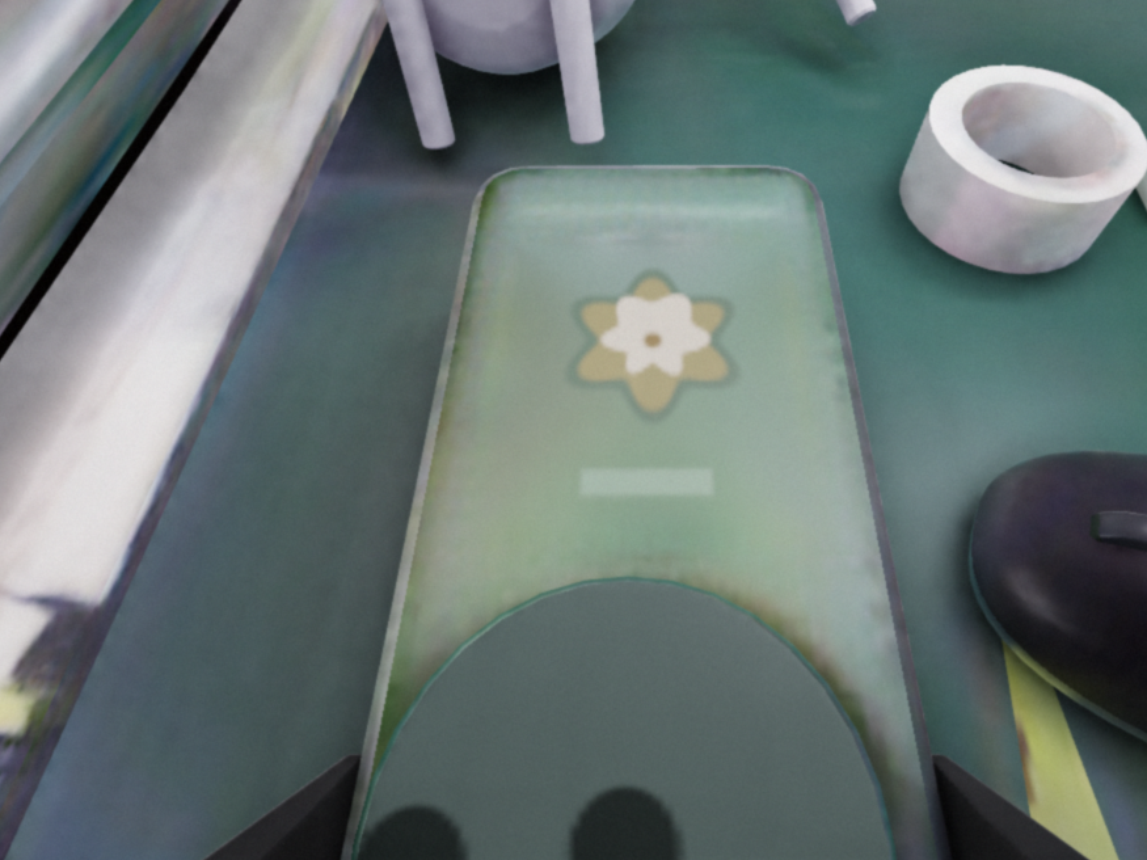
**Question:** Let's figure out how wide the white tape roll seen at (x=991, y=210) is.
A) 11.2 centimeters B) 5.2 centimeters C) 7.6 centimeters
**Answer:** B

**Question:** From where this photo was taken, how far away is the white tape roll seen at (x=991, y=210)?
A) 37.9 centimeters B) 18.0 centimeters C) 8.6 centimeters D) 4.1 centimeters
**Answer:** B

